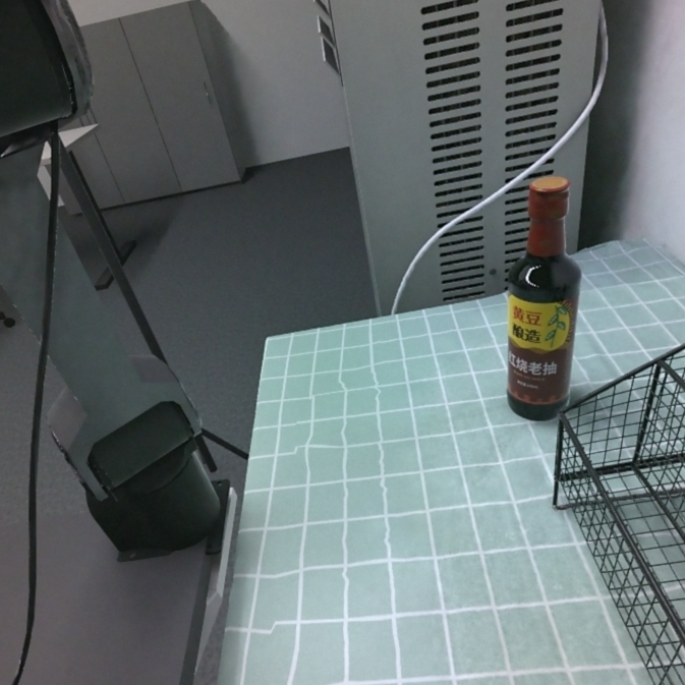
**Question:** is the dark soy sauce bottle near (551, 297) more distant from the lens than the spot at pixel (245, 424)
(A) No
(B) Yes
**Answer:** A

**Question:** Distance of the black wire container near (602, 470) from the lens?
(A) 83.5 cm
(B) 43.8 cm
**Answer:** B

**Question:** Estimate the distance between the camera and the spot at pixel (382, 33).
(A) 67.2 cm
(B) 109.7 cm
**Answer:** A

